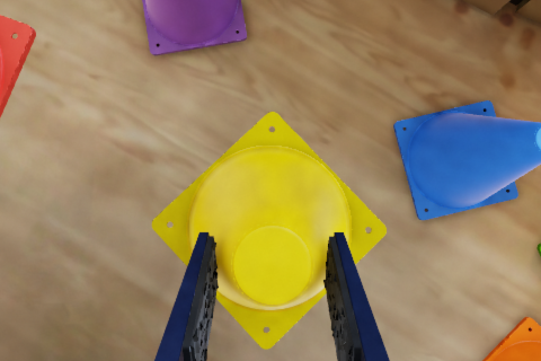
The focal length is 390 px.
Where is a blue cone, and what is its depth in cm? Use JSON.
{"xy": [471, 140], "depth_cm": 38.9}
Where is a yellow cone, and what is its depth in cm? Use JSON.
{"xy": [262, 221], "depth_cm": 12.6}
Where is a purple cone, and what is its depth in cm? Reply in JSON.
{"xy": [182, 5], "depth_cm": 44.0}
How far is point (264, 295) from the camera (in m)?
0.121
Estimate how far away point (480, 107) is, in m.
0.493
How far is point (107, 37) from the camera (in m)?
0.513
